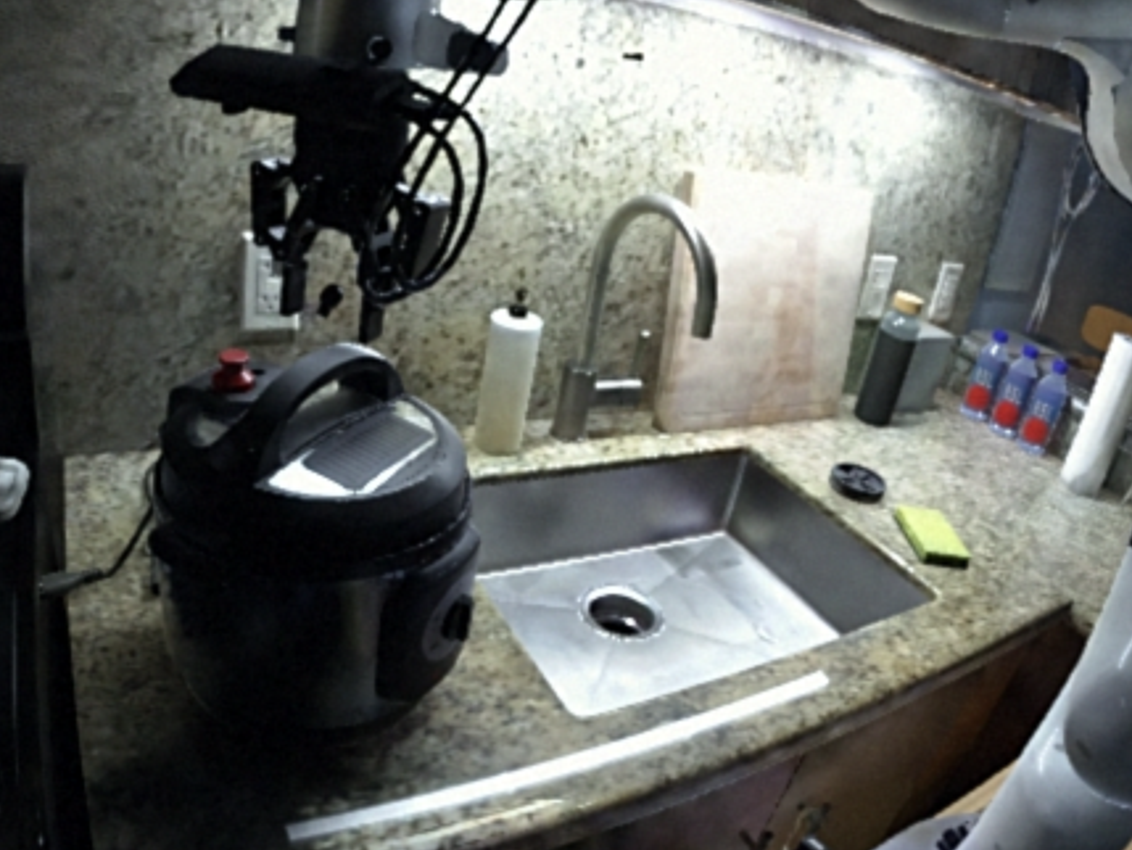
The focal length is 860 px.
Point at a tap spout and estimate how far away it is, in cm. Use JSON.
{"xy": [703, 249], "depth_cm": 90.4}
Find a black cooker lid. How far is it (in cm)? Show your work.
Position in the image: (341, 407)
Endpoints: (163, 452), (467, 452)
Size in the image = 467 - 163 = 304 px
Physical size: about 21.5 cm
Distance = focal length * physical size / size in the image = 860 * 21.5 / 304 = 60.8 cm
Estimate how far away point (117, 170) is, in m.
0.797
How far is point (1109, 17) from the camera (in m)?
0.320
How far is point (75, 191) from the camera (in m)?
0.784
